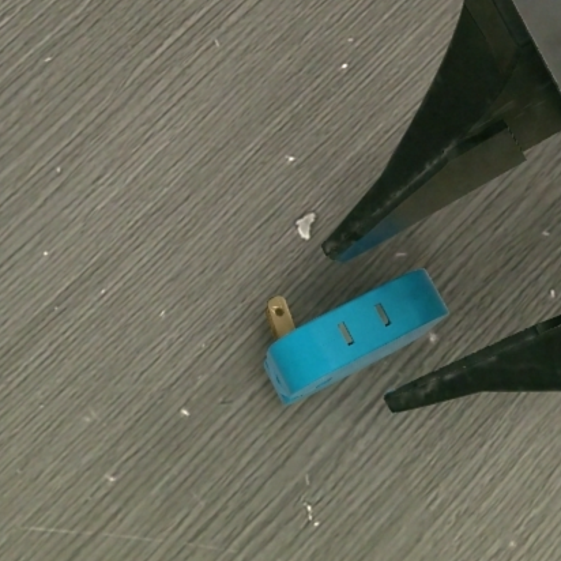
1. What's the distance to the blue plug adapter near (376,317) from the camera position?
Approximately 0.275 m.
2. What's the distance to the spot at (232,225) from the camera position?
Approximately 0.347 m.
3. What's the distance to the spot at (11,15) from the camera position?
Approximately 0.361 m.
